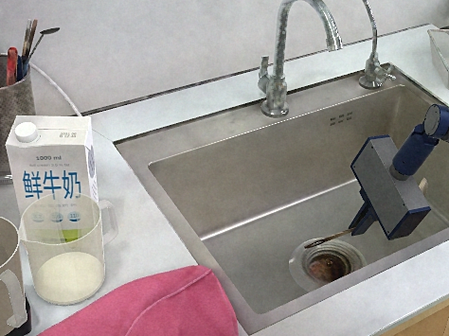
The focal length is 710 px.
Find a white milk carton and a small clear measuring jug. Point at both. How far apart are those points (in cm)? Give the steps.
White milk carton: pixel (73, 161), depth: about 88.2 cm
Small clear measuring jug: pixel (73, 283), depth: about 87.5 cm
Offset across the image: about 15.0 cm
Depth offset = 88.2 - 87.5 = 0.7 cm
Distance = sqrt(offset across the image^2 + depth offset^2) = sqrt(15.0^2 + 0.7^2) = 15.0 cm
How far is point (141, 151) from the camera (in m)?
1.172
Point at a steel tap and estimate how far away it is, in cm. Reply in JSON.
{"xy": [277, 83], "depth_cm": 125.7}
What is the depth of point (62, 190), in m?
0.901
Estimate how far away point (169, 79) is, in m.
1.301
